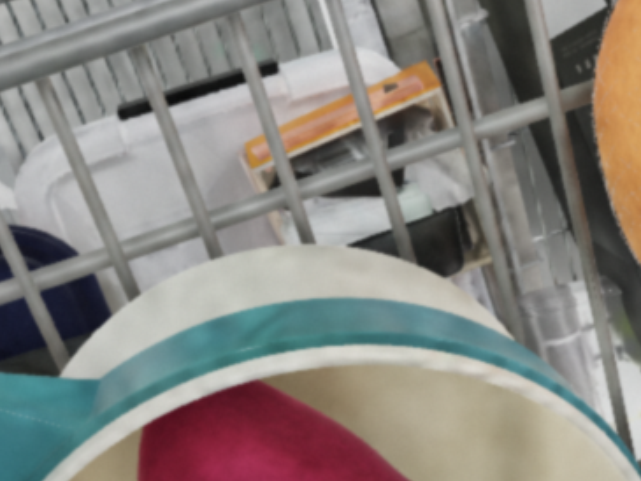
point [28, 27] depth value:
85.3 cm
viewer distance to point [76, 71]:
87.5 cm
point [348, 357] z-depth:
12.9 cm
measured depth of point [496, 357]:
13.8 cm
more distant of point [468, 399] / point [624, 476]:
point [468, 399]
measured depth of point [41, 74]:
16.3 cm
